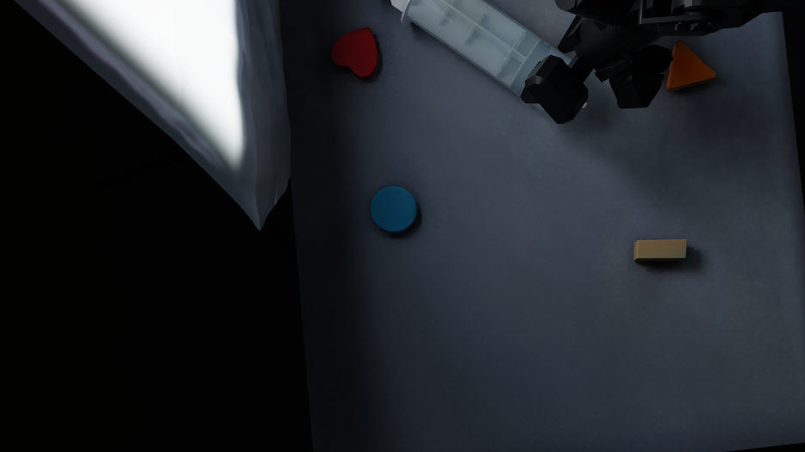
Question: I'm wondering whether the red heart block located at (362, 43) is less wide than 2 cm.
A: Yes
B: No
Answer: B: No

Question: how wide the blue round block located at (395, 204) is?
A: 9.8 cm
B: 17.6 cm
C: 5.4 cm
Answer: C: 5.4 cm

Question: What's the depth of the blue round block located at (395, 204) in this frame?
A: 223.2 cm
B: 107.3 cm
Answer: B: 107.3 cm

